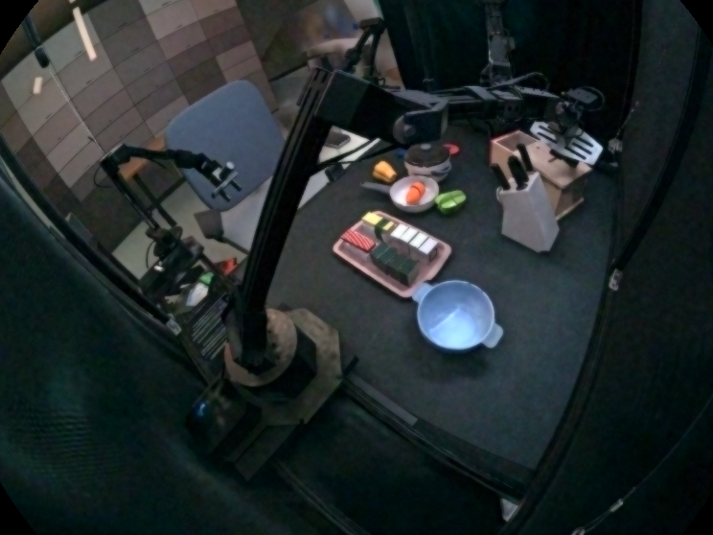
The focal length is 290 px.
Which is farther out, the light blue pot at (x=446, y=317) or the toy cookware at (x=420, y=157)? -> Farther: the toy cookware
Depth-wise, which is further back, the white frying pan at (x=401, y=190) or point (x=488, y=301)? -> The white frying pan at (x=401, y=190) is further.
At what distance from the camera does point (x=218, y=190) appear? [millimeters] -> Point (x=218, y=190) sits about 716mm away.
